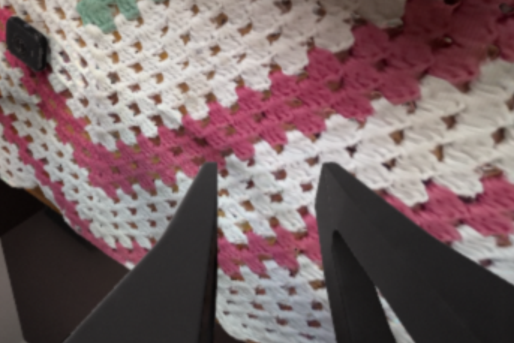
From the image, the width of the black rounded block at (24, 42) is estimated at 4cm.
